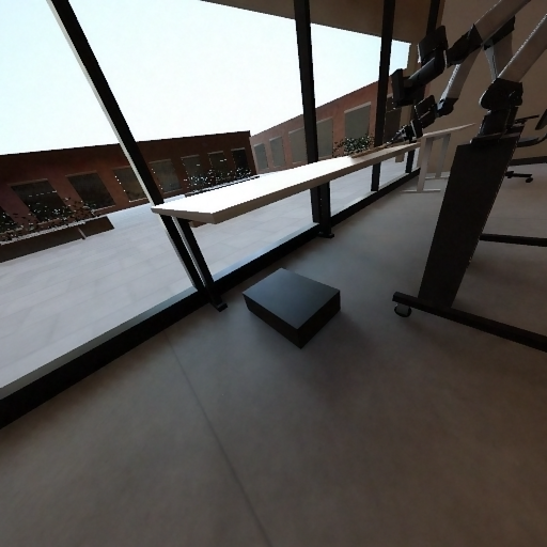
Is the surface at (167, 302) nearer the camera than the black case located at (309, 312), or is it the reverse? the black case located at (309, 312)
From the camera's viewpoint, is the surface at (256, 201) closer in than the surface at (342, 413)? yes
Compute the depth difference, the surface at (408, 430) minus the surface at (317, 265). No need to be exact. -99 centimetres
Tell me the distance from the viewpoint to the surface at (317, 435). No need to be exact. 64 centimetres
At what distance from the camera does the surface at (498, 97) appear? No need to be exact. 58 centimetres
